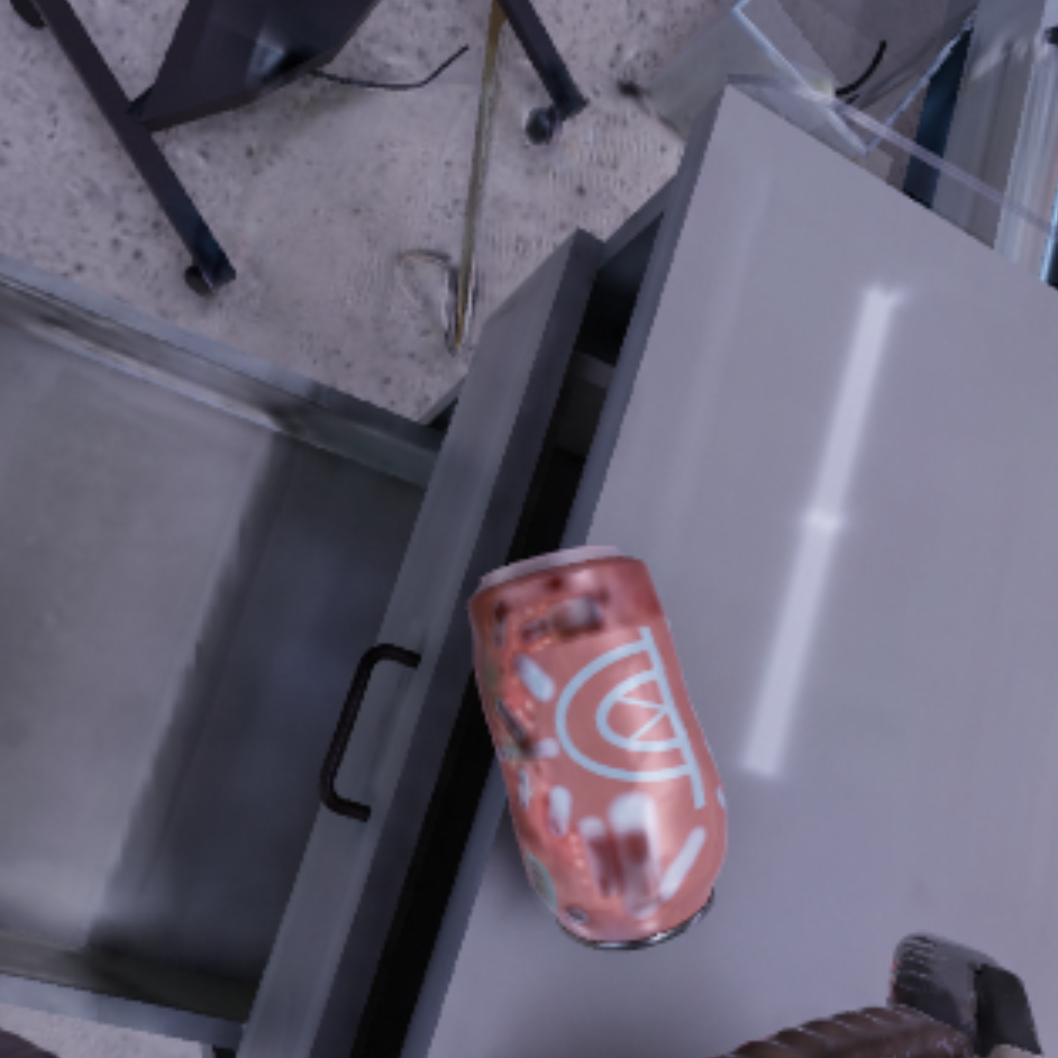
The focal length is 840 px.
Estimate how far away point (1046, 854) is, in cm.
38.8
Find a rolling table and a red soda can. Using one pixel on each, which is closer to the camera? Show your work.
Rolling table: pixel (217, 48), depth ≈ 107.4 cm
Red soda can: pixel (587, 783), depth ≈ 25.2 cm
Comparison: 25.2 < 107.4
Closer to the camera: red soda can
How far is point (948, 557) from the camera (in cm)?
38.1
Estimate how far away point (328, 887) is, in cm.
45.9
